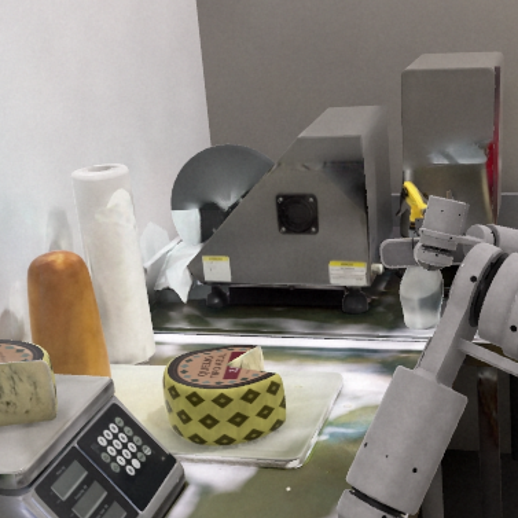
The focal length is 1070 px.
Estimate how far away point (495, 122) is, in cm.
207.0
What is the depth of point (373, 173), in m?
2.18
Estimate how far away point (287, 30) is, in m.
2.67
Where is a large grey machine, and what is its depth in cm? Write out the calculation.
Location: (293, 223)
Edges: (173, 219), (391, 207)
Apparent size = sqrt((391 - 173)^2 + (219 - 207)^2) = 218 px
Real size: about 47.7 cm
Depth = focal length * real size / apparent size = 1070 * 47.7 / 218 = 234.1 cm
